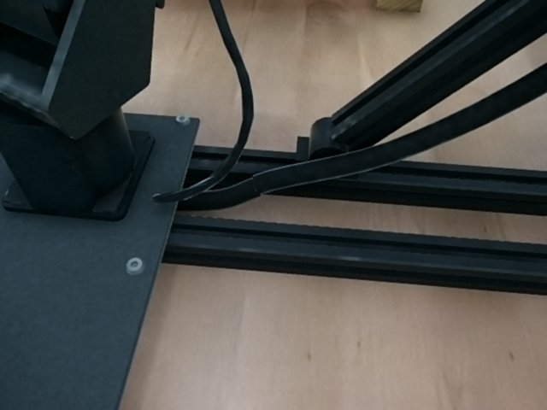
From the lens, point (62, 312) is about 0.21 meters away.
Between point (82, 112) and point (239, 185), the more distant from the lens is point (239, 185).
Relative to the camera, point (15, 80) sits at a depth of 0.18 meters.
